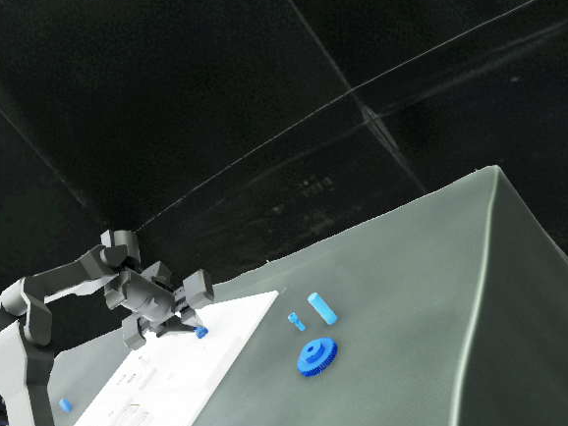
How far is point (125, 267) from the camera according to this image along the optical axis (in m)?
1.176

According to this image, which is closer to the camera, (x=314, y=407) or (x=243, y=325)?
(x=314, y=407)

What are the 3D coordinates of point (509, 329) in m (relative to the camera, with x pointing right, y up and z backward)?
(0.276, -0.143, -0.908)

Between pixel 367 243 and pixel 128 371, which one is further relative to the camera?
pixel 128 371

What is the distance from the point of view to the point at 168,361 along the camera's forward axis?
1.311m

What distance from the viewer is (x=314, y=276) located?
1.216 metres

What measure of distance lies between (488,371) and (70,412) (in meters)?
0.924

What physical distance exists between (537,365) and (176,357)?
61.1 centimetres

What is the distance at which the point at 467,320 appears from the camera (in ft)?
2.818

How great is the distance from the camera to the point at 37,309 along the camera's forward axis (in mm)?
904

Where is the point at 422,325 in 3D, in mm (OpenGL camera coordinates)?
(171, -139, -911)

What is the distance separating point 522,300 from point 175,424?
0.538 meters

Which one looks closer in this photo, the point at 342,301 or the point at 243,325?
the point at 342,301

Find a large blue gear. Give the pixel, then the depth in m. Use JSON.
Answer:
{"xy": [327, 346], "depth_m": 0.993}

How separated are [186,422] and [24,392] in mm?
309

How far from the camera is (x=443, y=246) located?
1.026m

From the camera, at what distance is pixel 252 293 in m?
1.326

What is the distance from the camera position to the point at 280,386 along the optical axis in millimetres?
1012
